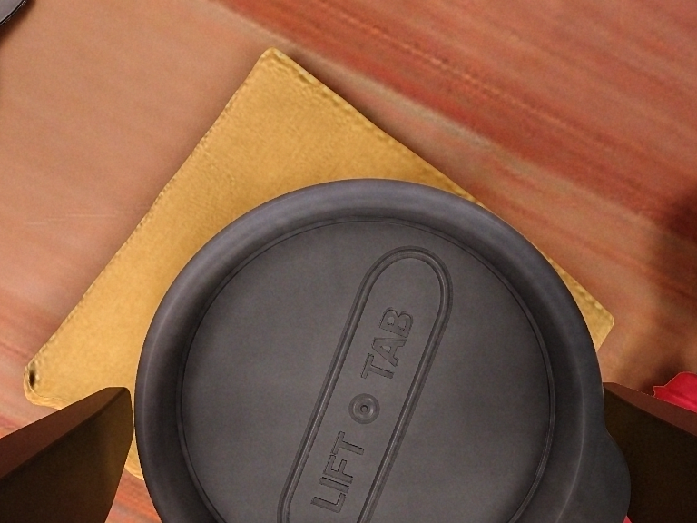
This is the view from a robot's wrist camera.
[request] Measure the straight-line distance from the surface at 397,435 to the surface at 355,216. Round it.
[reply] 3 cm.
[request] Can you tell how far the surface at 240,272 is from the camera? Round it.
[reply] 8 cm.
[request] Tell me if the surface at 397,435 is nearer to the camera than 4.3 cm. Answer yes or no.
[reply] No.
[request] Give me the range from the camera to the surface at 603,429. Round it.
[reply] 8 cm.
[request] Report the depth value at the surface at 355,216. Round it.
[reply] 8 cm.
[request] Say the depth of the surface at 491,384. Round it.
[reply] 9 cm.
